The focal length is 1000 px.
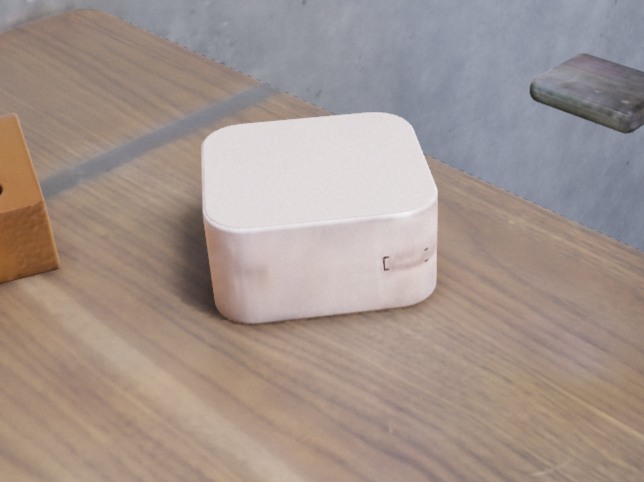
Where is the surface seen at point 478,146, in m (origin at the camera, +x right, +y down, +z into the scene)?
(0.191, -0.115, 1.220)

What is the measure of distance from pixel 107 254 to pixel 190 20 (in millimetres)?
402

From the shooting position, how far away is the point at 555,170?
1.369m

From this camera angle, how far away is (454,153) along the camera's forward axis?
3.911 ft

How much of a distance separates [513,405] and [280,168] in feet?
0.495

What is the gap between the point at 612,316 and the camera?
44.4 centimetres

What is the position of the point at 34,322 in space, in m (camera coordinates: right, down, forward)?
(-0.130, 0.037, 0.463)

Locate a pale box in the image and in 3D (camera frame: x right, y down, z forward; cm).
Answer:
(280, 259), at (-1.8, 0.8, 43.3)

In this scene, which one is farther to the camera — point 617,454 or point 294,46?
point 294,46

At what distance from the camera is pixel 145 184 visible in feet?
1.831

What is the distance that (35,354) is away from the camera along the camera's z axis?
0.444 meters

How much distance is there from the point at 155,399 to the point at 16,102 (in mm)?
306

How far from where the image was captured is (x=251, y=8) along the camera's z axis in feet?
2.941

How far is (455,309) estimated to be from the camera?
454 millimetres

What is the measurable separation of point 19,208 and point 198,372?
0.395ft

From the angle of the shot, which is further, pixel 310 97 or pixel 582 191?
pixel 582 191

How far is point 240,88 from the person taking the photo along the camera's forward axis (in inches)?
25.70

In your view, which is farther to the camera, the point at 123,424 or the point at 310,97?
the point at 310,97
